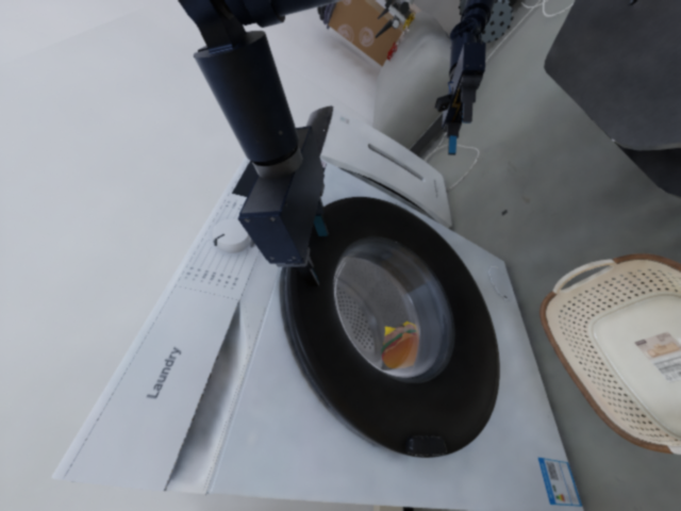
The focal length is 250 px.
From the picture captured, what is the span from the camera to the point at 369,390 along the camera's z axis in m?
0.353

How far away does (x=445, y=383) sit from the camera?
44.0 centimetres

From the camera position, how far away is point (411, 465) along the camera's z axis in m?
0.355

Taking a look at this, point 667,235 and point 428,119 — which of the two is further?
point 428,119

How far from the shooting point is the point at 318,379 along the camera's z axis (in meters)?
0.324

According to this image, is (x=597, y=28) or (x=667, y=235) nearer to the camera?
(x=597, y=28)

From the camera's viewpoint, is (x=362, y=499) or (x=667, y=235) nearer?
(x=362, y=499)

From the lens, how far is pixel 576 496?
485 millimetres

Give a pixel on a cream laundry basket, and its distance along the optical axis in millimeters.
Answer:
(635, 362), 505 millimeters

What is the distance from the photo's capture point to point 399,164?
1121 millimetres

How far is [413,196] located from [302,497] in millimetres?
980

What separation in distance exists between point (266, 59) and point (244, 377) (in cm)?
33.0

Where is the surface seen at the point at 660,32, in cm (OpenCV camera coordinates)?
(43.1, -30.0, 33.8)

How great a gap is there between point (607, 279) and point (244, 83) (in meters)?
0.721

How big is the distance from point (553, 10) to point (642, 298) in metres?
1.316

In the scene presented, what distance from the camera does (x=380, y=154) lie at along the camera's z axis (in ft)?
3.459

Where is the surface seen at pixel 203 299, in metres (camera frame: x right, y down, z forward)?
(-0.185, 0.060, 0.340)

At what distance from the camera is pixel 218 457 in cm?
26.6
